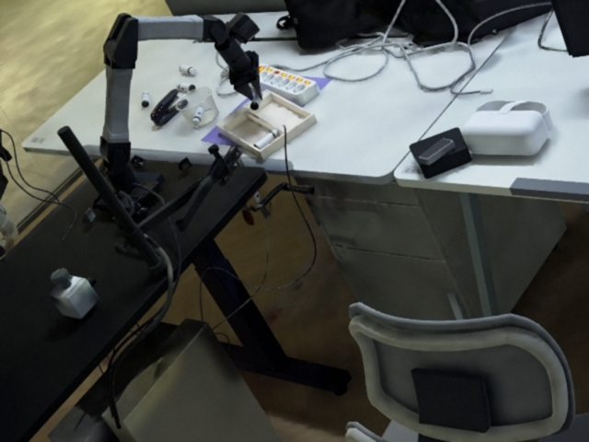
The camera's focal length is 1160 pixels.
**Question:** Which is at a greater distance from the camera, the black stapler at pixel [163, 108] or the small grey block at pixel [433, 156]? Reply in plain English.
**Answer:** The black stapler sits farther back.

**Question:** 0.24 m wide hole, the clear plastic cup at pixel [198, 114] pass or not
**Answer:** yes

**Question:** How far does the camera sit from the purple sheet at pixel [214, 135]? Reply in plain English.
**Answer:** About 3.29 m from the camera.

